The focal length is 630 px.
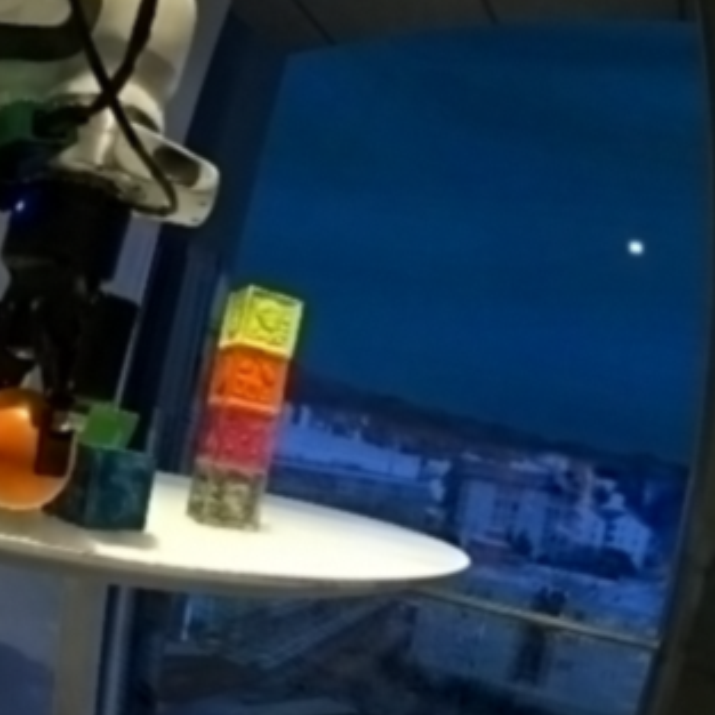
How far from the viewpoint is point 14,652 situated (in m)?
1.33

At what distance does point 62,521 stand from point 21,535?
3.00 inches

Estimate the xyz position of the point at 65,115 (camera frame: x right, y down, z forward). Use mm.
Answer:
(-125, -111, 245)

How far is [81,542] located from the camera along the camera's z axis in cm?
32.7

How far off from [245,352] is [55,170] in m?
0.26

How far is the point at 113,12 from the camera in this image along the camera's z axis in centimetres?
34.1

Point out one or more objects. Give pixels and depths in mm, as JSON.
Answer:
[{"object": "red block", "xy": [261, 391], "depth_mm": 554}, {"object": "yellow block", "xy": [275, 330], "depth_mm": 563}, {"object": "orange", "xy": [3, 448], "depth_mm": 299}, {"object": "pink block", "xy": [225, 446], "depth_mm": 533}, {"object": "grey block", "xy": [222, 499], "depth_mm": 526}]

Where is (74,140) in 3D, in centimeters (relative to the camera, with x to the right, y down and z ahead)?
(-13.4, -11.0, 27.4)

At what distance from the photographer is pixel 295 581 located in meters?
0.37

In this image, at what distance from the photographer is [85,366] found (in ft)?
0.99

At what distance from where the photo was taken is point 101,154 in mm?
332

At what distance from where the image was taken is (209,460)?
0.53 metres

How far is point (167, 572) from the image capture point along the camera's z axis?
0.33m
